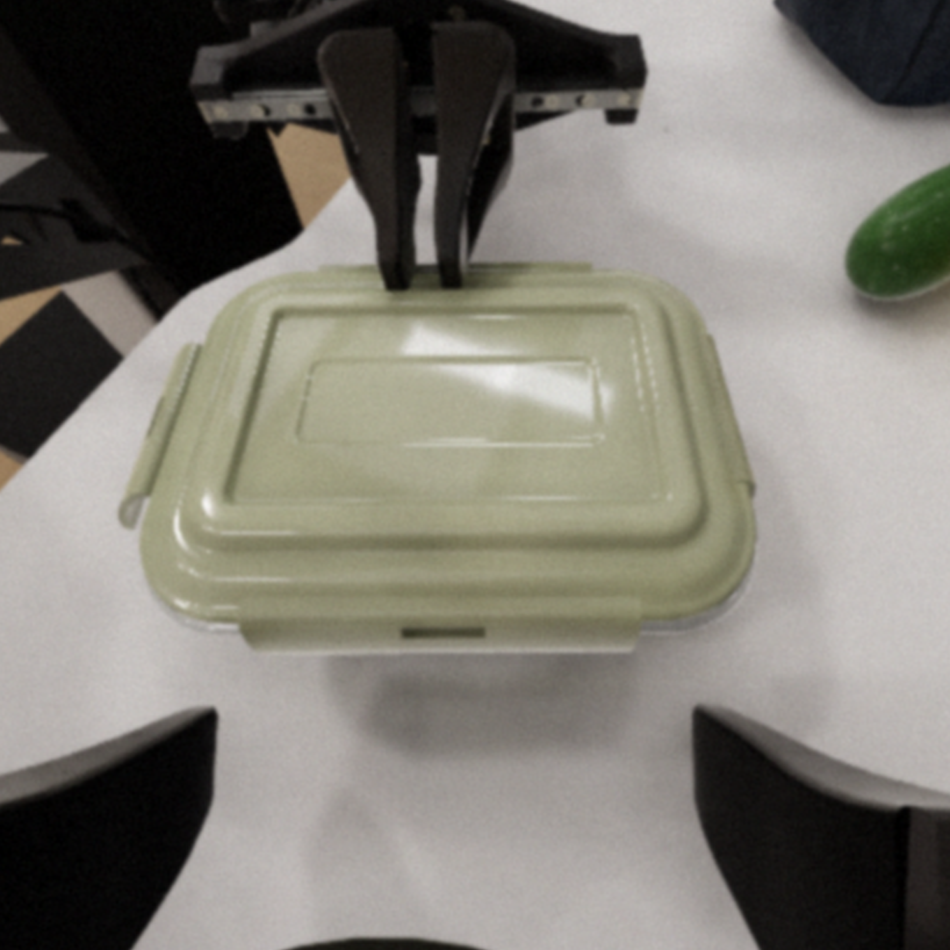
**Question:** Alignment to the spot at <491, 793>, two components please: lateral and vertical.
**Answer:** 0.007 meters right and 0.022 meters down.

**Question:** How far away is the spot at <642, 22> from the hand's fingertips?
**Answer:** 0.414 meters, roughly.

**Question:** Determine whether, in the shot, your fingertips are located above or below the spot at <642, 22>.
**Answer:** In the shot, the fingertips are below the spot at <642, 22>.

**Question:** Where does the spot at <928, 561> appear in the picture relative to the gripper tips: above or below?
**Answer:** The spot at <928, 561> appears above the gripper tips in the picture.

